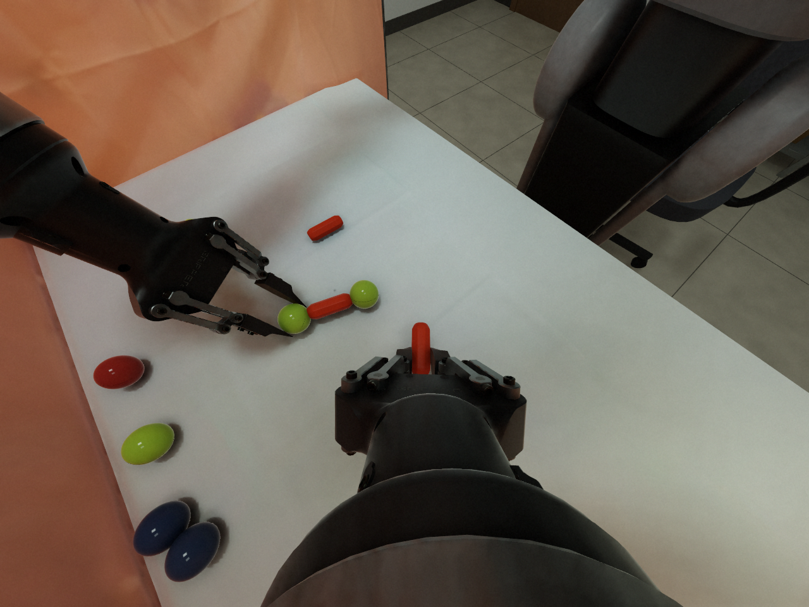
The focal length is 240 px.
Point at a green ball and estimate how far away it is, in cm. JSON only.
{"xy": [138, 449], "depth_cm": 21.0}
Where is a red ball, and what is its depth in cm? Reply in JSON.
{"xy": [105, 374], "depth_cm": 23.4}
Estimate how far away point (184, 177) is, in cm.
38.1
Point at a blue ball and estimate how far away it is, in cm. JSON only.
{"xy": [189, 552], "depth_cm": 18.5}
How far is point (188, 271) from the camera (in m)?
0.182
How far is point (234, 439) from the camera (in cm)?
24.2
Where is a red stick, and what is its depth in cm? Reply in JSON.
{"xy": [331, 305], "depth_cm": 26.8}
